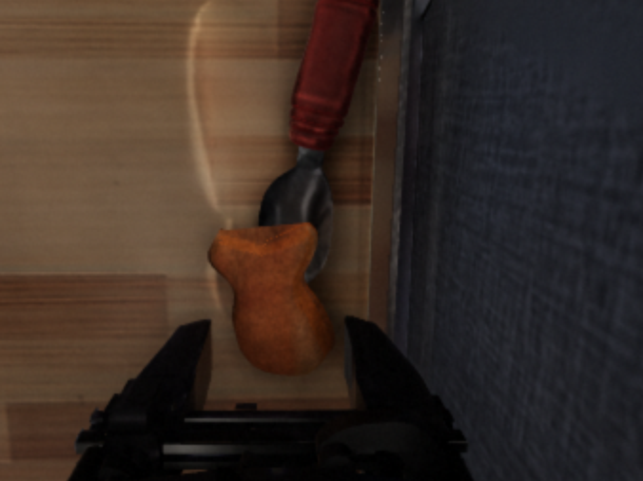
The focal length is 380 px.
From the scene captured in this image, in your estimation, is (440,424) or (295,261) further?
(295,261)

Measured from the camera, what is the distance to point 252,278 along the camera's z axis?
15.6 cm

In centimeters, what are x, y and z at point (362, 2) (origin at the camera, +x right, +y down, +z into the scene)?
(1.4, -8.9, 12.6)

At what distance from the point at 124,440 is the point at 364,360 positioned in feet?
0.228

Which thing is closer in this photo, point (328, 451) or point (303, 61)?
point (328, 451)

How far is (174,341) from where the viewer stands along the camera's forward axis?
138 mm

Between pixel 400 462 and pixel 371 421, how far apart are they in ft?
0.056

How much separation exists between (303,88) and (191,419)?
11.1 centimetres

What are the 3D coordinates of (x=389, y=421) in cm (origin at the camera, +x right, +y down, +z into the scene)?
(1.4, 3.9, 10.3)

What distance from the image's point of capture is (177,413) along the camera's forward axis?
4.35 inches

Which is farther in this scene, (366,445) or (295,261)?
(295,261)

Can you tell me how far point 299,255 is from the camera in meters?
0.150

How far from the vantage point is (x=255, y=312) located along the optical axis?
0.161 m

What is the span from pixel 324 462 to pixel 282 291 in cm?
6.7

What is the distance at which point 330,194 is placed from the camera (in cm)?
15.9

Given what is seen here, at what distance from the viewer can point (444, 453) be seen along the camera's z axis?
108 millimetres

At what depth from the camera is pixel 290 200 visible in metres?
0.162
